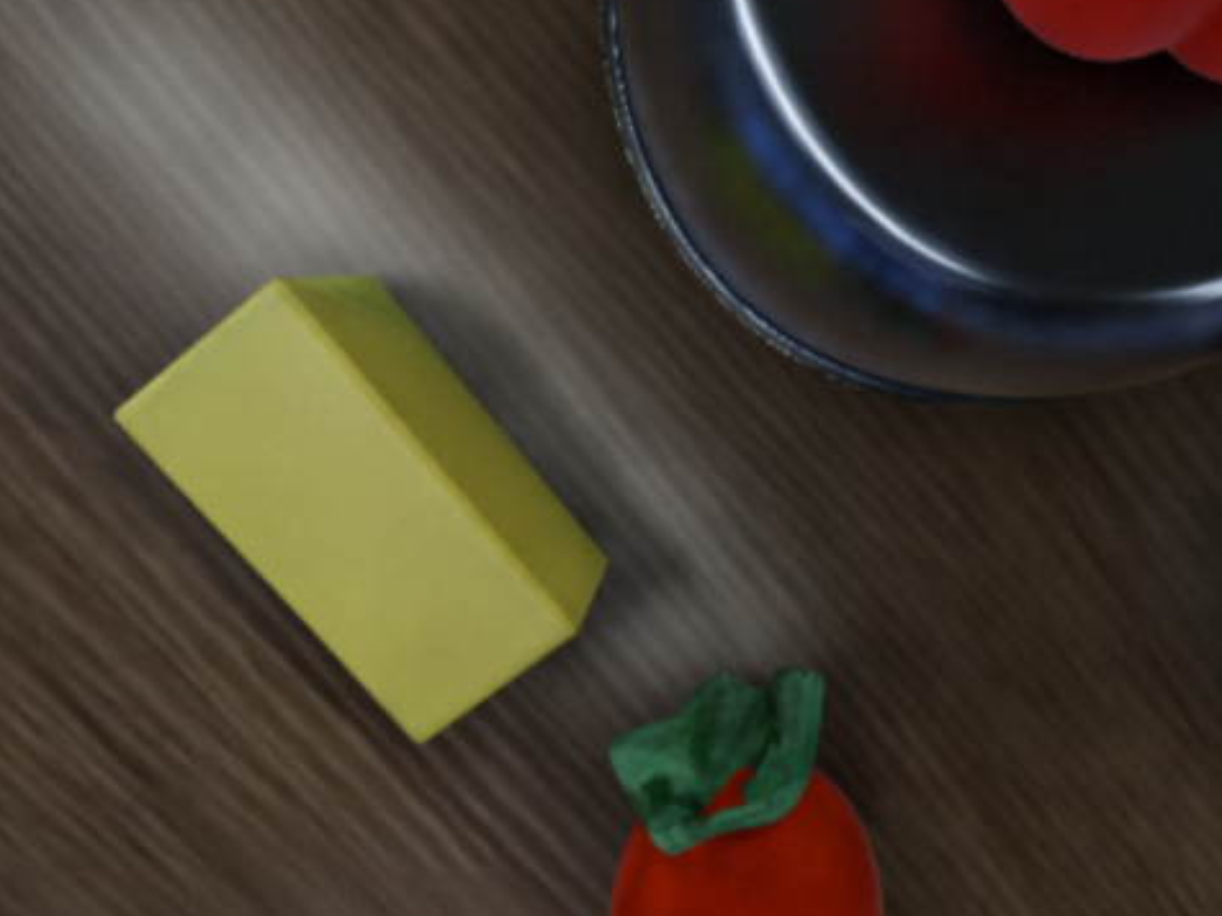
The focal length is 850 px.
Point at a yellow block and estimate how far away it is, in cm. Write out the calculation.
Location: (322, 410)
Opposite edges: (223, 321), (518, 674)
Size in the image = √((518 - 223)² + (674 - 321)²) = 460 px
Physical size ≈ 5.9 cm
Distance from the camera = focal length · physical size / size in the image = 850 · 5.9 / 460 = 10.9 cm
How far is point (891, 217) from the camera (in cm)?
8.6
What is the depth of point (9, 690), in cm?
15.0
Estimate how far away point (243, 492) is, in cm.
11.1
